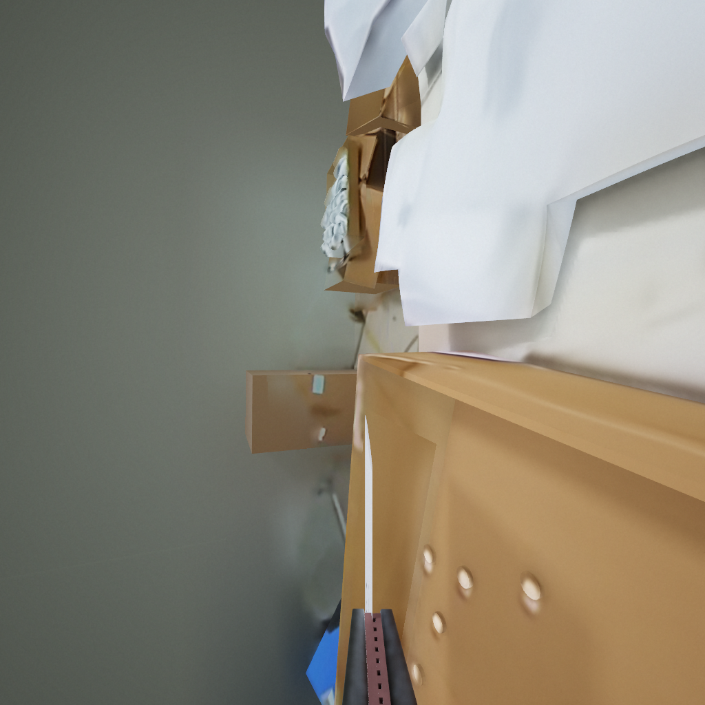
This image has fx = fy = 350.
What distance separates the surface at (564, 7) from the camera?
~0.121 meters.
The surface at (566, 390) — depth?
~0.150 meters.
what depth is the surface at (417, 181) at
~0.246 meters.
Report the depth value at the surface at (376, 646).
~0.108 meters.
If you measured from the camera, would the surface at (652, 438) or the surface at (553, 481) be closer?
The surface at (652, 438).
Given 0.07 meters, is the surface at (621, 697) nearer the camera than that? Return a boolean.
False
